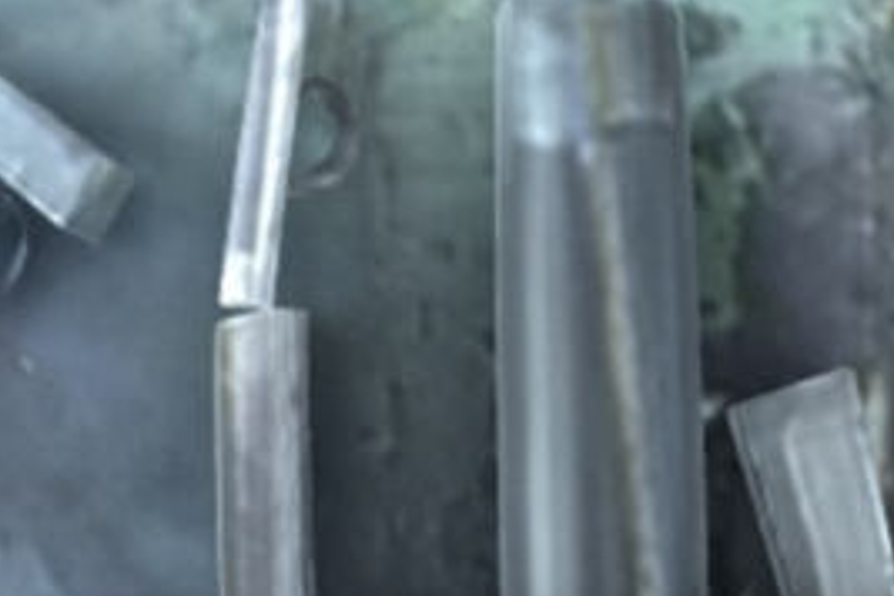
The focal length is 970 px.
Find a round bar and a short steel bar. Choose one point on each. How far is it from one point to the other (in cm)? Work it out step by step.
Round bar: pixel (637, 440), depth ≈ 9.5 cm
Short steel bar: pixel (65, 182), depth ≈ 11.2 cm
Gap in the image plane ≈ 7.5 cm
Depth gap = 11.2 − 9.5 = 1.7 cm
Distance = √(gap in the image plane² + depth gap²) = √(7.5² + 1.7²) = 7.7 cm
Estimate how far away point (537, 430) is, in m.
0.097
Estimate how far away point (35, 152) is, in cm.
11.4
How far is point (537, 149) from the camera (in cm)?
10.4
